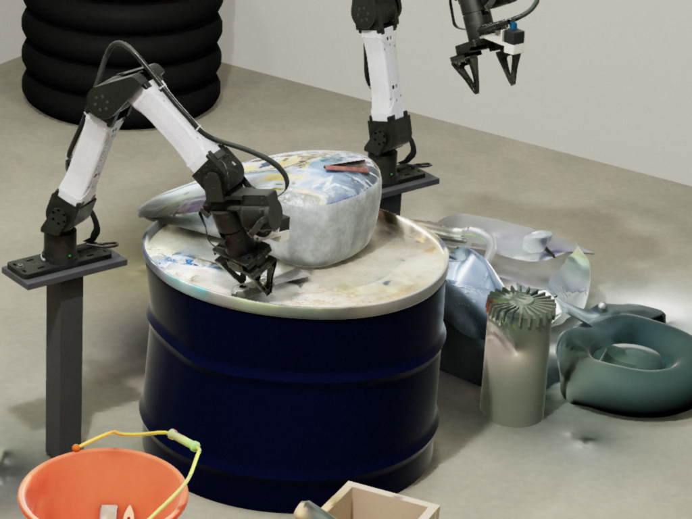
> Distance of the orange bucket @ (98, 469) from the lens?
13.5 feet
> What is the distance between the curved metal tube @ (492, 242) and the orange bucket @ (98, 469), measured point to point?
4.4 feet
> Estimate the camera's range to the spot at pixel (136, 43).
19.9 feet
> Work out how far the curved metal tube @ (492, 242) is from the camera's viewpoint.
16.8 feet
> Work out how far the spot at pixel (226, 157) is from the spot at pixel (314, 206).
0.9 feet
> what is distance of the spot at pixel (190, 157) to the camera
13.4 feet
